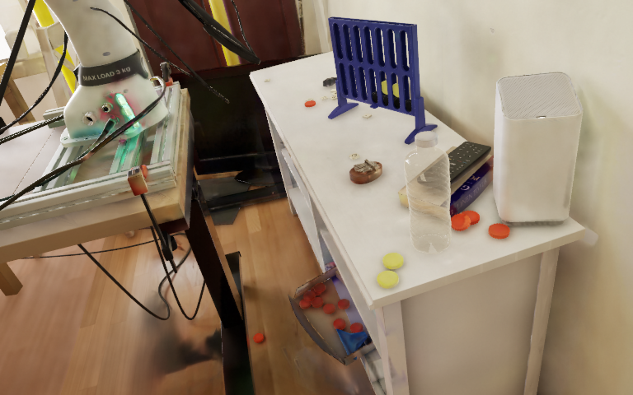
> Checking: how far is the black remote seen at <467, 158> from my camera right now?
I'd say 83.9 cm.
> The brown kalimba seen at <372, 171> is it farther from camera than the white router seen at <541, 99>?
yes
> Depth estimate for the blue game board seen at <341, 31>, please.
Roughly 108.4 cm.
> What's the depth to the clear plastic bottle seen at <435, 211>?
About 67.1 cm from the camera.
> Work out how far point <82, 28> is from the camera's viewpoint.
It's roughly 84.1 cm from the lens.
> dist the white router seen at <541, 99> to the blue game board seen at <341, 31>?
My estimate is 55.8 cm.
